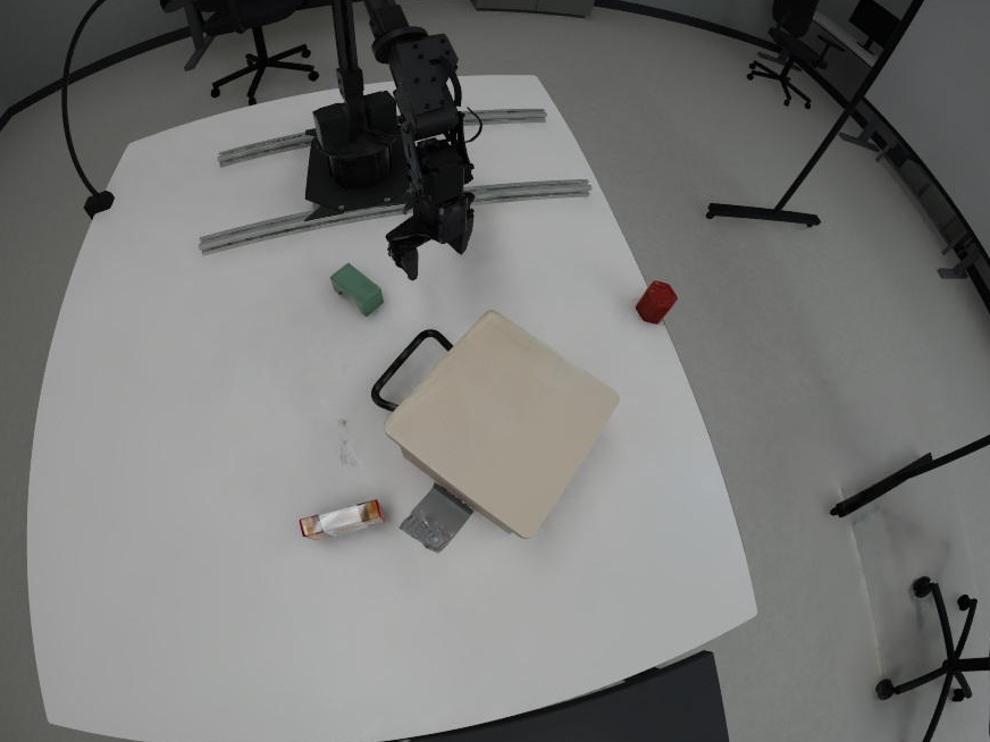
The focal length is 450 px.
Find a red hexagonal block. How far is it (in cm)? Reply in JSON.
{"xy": [659, 306], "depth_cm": 52.3}
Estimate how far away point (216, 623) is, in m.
0.350
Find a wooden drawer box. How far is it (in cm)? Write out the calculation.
Position in the image: (538, 409)
Opposite edges: (430, 372), (576, 471)
Size in the image = √((576 - 430)² + (471 - 372)²) = 176 px
Physical size ≈ 14.7 cm
Depth = focal length × physical size / size in the image = 450 × 14.7 / 176 = 37.6 cm
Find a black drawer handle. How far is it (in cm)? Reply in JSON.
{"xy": [408, 352], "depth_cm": 45.5}
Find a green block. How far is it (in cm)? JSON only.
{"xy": [358, 292], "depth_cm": 49.5}
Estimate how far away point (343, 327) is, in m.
0.508
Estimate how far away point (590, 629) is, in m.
0.395
